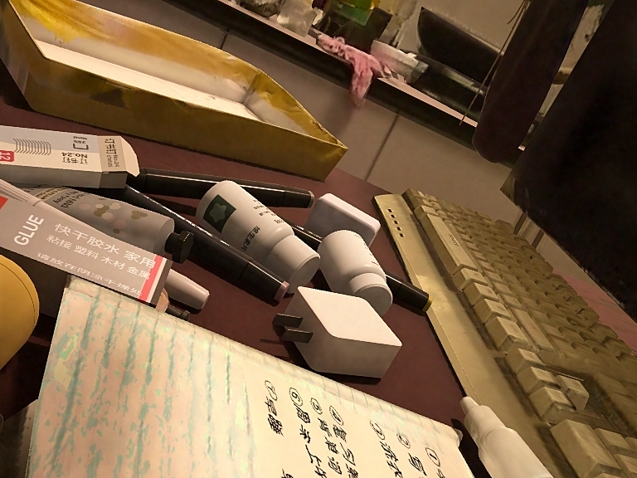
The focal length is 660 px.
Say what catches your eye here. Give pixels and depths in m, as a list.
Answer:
- small white bottle [506,463]: 0.298 m
- tray [101,84]: 0.477 m
- square white charger [352,326]: 0.336 m

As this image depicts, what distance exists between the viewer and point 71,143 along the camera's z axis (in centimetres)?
36.8

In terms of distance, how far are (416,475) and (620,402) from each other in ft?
0.566

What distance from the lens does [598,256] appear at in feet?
1.781

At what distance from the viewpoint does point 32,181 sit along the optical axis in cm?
35.2

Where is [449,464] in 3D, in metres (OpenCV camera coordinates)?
(0.059, 0.102, 0.300)

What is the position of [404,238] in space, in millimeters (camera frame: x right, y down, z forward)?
(74, 0, 571)

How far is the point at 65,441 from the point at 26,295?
0.178 ft

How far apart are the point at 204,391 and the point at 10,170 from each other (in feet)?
0.586

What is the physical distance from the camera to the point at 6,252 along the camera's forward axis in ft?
0.821

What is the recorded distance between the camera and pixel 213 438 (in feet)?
0.751

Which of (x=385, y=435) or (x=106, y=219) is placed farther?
(x=106, y=219)

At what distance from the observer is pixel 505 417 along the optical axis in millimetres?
354

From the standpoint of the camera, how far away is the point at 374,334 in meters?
0.340

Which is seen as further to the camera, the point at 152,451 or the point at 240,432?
the point at 240,432

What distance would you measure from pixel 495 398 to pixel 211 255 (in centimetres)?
17.7

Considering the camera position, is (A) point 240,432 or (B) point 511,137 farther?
(B) point 511,137

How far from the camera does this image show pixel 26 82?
18.71 inches
